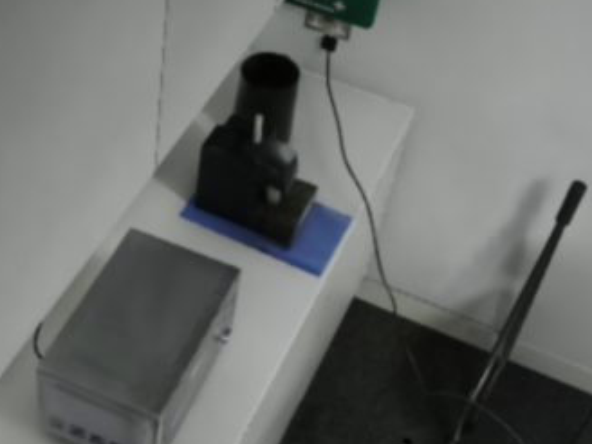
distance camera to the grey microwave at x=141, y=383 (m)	2.18
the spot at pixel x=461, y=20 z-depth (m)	3.05
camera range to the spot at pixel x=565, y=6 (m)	2.91
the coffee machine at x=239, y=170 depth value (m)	2.74
